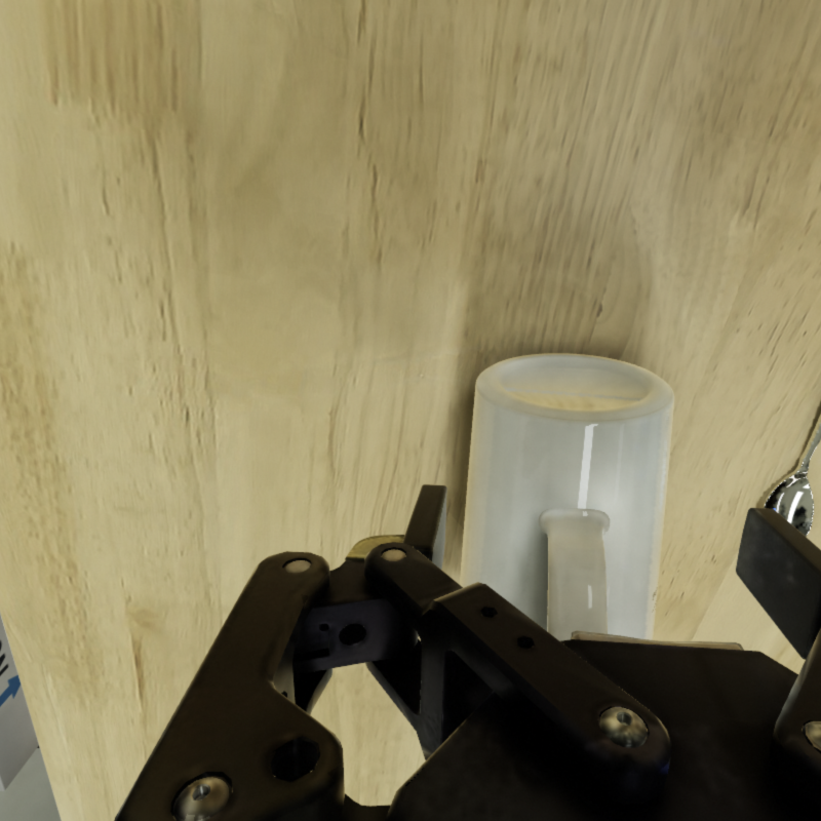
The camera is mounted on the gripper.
<question>What's the planar correction from the current tool axis to the point at (32,235)?</question>
<answer>205 mm left; 84 mm up</answer>
<question>Is the gap between the fingertips and the point at (580,151) smaller than 200 mm? True or false?</question>
<answer>true</answer>
<question>What's the remaining forward stroke to the point at (733,565)?</question>
<answer>roughly 89 mm</answer>
